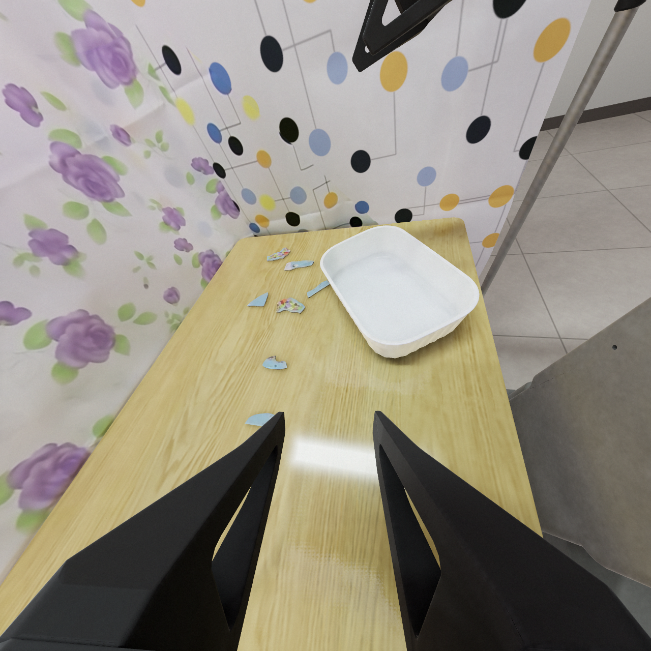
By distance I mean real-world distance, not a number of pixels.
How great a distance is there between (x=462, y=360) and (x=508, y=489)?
14.2 cm

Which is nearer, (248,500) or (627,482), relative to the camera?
(248,500)

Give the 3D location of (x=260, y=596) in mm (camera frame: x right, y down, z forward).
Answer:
(-66, 274, 213)

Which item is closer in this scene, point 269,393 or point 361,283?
point 269,393

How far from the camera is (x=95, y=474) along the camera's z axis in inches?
12.98

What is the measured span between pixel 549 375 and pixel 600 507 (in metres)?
0.125

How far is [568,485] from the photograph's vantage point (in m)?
0.223

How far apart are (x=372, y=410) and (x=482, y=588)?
10.51 inches

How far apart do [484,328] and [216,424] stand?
43.4cm

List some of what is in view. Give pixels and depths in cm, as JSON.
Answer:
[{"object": "white storage bin", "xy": [390, 265], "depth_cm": 43.0}]

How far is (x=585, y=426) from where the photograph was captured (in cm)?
20.6

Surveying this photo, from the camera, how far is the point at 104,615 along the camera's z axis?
3.0 centimetres

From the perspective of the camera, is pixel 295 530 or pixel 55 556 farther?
pixel 55 556

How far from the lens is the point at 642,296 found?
3.241 feet

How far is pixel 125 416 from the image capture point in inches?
14.94

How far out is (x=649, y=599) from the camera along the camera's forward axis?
1.113 feet

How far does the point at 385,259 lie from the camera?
44.3 cm

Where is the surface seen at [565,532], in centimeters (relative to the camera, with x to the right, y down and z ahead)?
(25.6, 22.0, 22.4)
